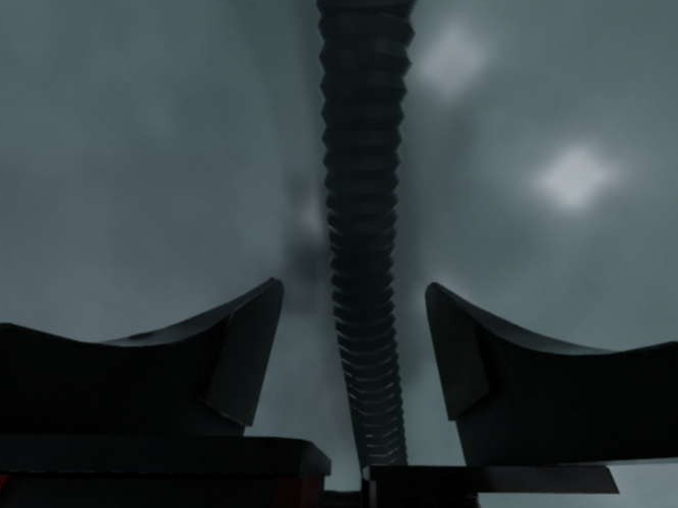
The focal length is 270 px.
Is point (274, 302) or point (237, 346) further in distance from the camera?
point (274, 302)

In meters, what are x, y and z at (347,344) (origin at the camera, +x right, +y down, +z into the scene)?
(0.006, 0.051, 0.151)

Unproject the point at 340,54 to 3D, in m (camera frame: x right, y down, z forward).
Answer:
(0.001, -0.066, 0.094)

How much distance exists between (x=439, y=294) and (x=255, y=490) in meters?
0.109

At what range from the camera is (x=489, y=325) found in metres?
0.084

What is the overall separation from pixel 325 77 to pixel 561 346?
0.369 ft

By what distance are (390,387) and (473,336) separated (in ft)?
0.302

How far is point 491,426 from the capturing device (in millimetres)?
80

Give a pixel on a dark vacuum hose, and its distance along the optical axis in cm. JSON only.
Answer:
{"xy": [368, 169], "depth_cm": 10.8}

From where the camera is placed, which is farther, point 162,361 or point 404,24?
point 404,24

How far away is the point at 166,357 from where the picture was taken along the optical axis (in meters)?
0.067

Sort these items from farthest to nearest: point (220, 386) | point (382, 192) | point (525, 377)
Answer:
point (382, 192), point (220, 386), point (525, 377)

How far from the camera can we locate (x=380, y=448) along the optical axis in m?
0.170

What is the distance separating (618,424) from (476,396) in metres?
0.049

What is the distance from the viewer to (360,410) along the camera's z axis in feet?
0.532

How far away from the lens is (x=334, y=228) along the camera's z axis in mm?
129

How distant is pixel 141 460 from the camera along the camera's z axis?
0.090ft

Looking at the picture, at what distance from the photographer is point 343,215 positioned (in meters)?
0.123
